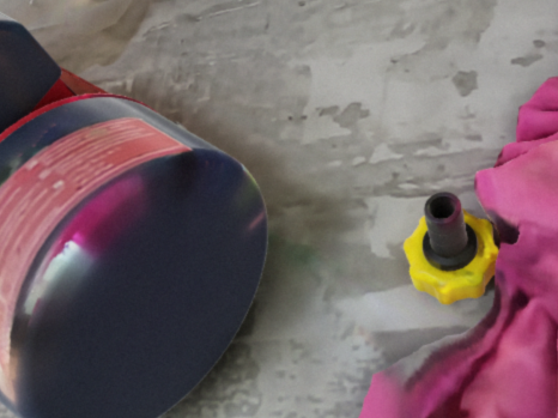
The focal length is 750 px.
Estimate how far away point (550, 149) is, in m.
0.290
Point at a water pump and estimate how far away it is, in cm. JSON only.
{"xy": [83, 319], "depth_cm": 23.2}
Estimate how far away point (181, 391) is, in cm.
30.0
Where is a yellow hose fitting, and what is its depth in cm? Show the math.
Pixel: (459, 240)
Endpoints: (429, 293), (472, 215)
Span in the image = √((472 - 429)² + (293 - 215)²) = 89 px
Actual span ≈ 3.5 cm
Distance from the camera = focal length · actual span / span in the image = 750 · 3.5 / 89 = 29.5 cm
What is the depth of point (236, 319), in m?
0.306
